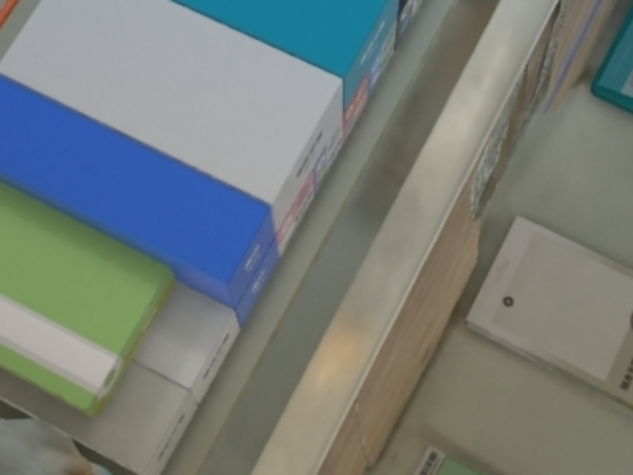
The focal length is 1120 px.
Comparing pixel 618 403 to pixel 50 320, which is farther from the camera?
pixel 618 403

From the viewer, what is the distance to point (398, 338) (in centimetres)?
81.3

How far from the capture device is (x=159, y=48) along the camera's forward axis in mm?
672

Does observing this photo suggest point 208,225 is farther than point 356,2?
No

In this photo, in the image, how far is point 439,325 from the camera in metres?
1.03

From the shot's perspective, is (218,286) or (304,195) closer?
(218,286)

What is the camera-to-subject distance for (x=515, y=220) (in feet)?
3.63

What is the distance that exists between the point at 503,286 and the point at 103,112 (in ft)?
1.76

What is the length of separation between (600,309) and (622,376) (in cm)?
6.7

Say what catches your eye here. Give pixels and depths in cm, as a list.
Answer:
- light grey box (177,335): 66.6 cm
- green box (70,325): 64.1 cm

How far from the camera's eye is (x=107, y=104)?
2.167ft

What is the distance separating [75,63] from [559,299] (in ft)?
1.90

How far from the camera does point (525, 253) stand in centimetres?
109.4

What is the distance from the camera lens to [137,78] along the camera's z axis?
26.21 inches

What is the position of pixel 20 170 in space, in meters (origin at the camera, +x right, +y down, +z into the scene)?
(-0.172, -0.039, 0.648)

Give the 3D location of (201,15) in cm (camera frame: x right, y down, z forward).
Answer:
(-7.0, -13.5, 67.9)

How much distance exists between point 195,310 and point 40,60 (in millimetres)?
177

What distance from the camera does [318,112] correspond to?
0.66 meters
